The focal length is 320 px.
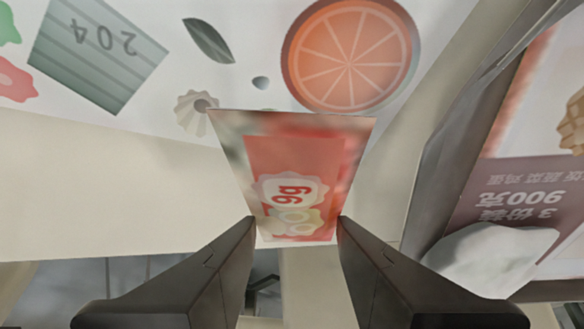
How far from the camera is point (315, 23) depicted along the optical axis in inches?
4.92

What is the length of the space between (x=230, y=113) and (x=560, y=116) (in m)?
0.157

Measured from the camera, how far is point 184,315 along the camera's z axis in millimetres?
75

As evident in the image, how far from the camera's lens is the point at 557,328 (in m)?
0.367

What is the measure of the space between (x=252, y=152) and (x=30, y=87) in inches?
4.53

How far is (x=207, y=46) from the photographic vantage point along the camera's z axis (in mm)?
132

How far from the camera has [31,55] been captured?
5.33 inches

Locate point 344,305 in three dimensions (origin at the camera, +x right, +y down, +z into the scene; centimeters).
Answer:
(8.0, 21.2, 48.9)

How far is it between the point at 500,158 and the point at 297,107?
0.380ft

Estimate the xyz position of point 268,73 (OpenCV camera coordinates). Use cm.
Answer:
(-1.0, -4.0, 14.1)

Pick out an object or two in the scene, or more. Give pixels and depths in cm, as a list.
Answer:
- dark tray (425, 218): 19.7 cm
- small red packet (287, 171): 11.8 cm

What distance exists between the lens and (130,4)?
0.120 m

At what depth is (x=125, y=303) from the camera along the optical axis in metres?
0.077

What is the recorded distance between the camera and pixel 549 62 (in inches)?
5.25

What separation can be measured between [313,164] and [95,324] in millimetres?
77

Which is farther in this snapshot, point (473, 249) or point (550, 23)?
point (473, 249)

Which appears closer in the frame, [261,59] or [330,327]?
[261,59]

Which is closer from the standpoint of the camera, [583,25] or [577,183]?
[583,25]
